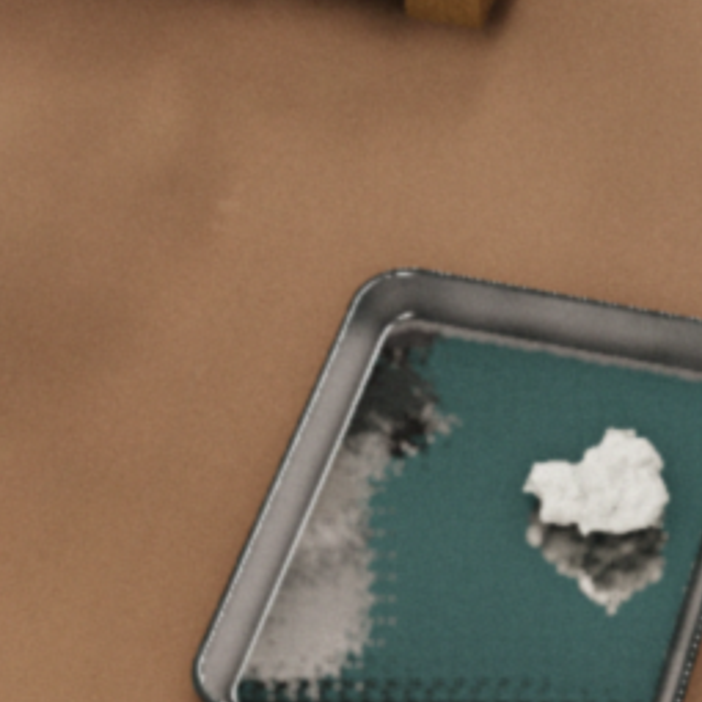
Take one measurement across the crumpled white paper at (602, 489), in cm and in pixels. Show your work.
Actual size: about 6.0 cm
Edges: (540, 519), (663, 462)
Size in pixels = sqrt((663 - 540)^2 + (519 - 462)^2) = 136 px
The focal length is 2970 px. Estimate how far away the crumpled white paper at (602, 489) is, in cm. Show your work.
Depth = focal length * actual size / size in pixels = 2970 * 6.0 / 136 = 131.0 cm
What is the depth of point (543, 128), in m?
1.476
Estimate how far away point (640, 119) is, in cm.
148.0
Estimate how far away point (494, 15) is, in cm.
153.1
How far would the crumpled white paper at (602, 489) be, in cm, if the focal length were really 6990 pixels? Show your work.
Depth = focal length * actual size / size in pixels = 6990 * 6.0 / 136 = 308.4 cm
